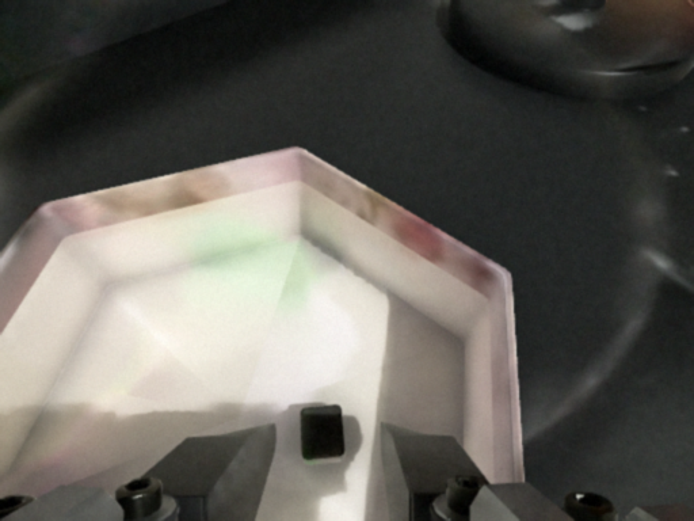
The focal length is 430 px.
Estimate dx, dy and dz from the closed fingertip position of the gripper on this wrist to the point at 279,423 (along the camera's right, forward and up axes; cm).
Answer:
(-1.5, 1.2, -0.3)

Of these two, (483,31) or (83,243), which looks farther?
(483,31)

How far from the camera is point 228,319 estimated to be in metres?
0.149

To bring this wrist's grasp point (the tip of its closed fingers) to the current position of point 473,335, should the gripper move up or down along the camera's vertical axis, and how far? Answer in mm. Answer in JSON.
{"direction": "up", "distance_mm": 23}

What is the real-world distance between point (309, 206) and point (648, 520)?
0.428ft

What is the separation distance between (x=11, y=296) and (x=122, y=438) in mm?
51

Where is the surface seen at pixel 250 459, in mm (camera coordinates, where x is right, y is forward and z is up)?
(-19, 85, -39)

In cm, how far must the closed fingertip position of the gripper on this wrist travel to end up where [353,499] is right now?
2.1

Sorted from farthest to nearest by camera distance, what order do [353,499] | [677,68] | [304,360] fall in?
1. [677,68]
2. [304,360]
3. [353,499]

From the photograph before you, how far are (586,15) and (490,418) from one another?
240mm

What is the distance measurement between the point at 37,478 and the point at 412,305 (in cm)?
12.4

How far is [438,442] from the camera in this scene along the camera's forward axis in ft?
0.265

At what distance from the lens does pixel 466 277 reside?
0.397 ft

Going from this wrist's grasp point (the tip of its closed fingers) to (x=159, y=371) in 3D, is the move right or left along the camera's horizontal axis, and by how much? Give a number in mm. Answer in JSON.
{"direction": "left", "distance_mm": 55}

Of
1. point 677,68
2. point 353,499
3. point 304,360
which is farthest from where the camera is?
point 677,68

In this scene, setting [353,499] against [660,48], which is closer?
[353,499]

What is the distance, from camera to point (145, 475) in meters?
0.066

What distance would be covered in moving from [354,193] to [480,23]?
0.169 metres

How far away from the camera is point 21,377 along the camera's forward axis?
0.402ft

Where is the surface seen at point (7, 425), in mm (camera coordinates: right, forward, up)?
(-95, 120, -46)

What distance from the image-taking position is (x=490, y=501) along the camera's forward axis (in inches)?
1.63

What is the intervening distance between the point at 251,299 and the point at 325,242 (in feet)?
0.115

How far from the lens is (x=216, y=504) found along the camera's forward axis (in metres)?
0.062

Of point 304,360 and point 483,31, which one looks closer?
point 304,360

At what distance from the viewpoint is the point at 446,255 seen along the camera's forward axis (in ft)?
0.395

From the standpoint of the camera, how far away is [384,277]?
153mm

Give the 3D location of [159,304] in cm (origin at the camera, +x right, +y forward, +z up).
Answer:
(-6.7, 15.3, -1.6)
